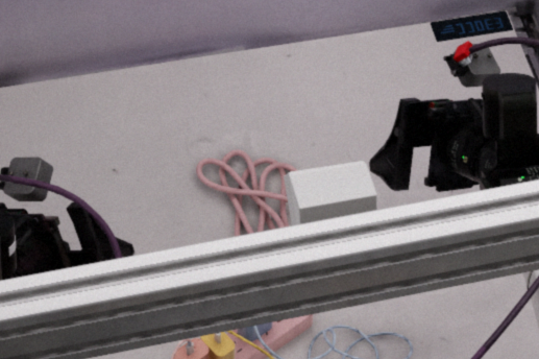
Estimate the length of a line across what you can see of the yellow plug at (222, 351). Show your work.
Physical span ≈ 3.3 cm
Endpoints: (209, 356), (234, 347)
Span in pixels = √((234 − 209)² + (356 − 347)²) = 27 px
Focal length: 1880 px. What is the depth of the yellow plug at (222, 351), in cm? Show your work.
Distance from the camera = focal length × physical span / span in pixels = 1880 × 3.3 / 27 = 229.8 cm
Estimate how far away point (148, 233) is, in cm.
241.0
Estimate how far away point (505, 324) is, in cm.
180.7
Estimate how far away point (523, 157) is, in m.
1.946
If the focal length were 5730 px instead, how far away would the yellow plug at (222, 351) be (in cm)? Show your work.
Distance from the camera = focal length × physical span / span in pixels = 5730 × 3.3 / 27 = 700.3 cm
